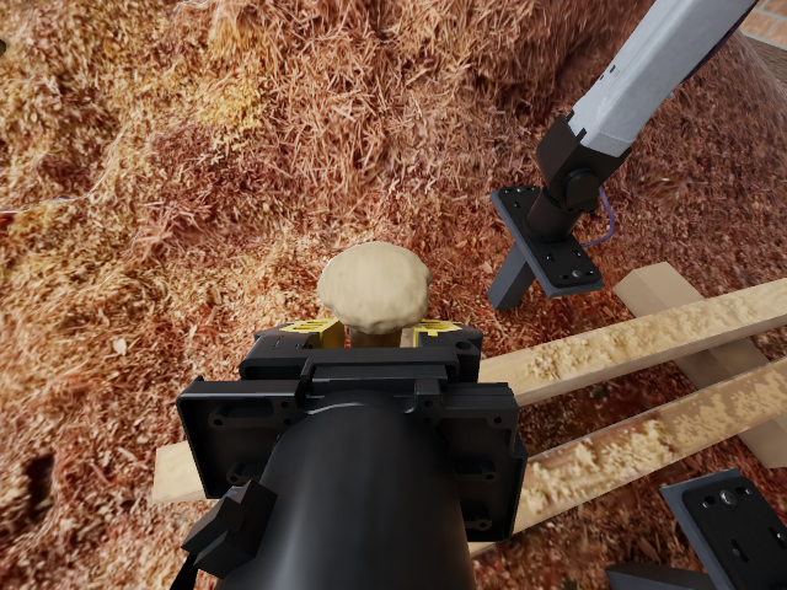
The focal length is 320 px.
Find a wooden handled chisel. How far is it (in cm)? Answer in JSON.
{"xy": [385, 277], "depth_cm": 13.7}
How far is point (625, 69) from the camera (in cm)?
29.1
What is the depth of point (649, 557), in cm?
42.1
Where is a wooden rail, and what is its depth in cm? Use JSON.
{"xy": [637, 456], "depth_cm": 30.6}
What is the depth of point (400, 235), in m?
0.64
